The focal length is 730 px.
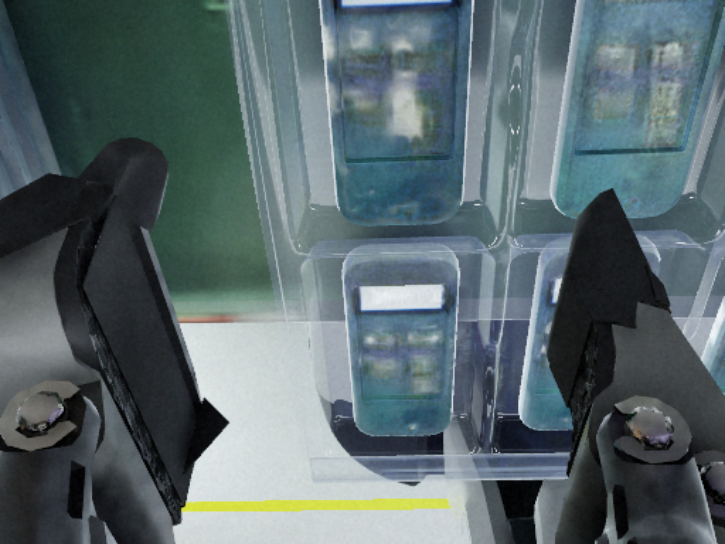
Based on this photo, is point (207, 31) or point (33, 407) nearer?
point (33, 407)

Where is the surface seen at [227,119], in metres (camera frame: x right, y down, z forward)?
(-0.055, -0.062, 0.296)

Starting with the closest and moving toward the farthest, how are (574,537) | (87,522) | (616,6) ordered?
(87,522)
(574,537)
(616,6)

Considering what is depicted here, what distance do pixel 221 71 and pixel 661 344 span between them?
0.734 ft

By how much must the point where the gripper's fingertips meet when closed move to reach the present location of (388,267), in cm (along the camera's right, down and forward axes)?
(1.0, 0.6, 19.1)

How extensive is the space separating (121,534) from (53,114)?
24.5cm

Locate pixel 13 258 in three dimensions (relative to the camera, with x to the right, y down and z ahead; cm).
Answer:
(-4.2, -0.2, 8.7)

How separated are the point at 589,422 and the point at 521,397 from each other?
0.305 metres

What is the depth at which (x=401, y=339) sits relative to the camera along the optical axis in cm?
35.7

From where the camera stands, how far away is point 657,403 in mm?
84

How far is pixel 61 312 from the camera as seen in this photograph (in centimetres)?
8.5

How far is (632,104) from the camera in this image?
0.275m

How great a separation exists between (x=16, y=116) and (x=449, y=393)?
23.7 centimetres

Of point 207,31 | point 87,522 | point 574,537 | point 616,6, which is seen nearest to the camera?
point 87,522

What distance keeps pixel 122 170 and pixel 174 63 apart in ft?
0.657

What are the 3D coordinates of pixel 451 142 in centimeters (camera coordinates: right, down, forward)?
(3.5, -5.1, 28.6)

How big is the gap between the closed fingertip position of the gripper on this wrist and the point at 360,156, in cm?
16.2

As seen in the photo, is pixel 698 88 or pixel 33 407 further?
pixel 698 88

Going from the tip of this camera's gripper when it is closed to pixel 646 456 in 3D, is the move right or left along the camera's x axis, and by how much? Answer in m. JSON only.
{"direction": "right", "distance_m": 0.029}

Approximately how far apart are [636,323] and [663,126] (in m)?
0.205

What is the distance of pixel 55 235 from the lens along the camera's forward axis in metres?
0.090

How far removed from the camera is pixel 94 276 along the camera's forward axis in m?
0.089

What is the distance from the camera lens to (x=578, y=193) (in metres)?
0.298

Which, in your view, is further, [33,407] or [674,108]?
[674,108]

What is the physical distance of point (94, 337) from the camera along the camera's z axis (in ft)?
0.293

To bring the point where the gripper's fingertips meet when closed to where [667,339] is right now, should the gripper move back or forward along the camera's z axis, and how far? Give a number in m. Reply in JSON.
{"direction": "back", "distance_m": 0.031}

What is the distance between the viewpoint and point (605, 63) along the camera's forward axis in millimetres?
265
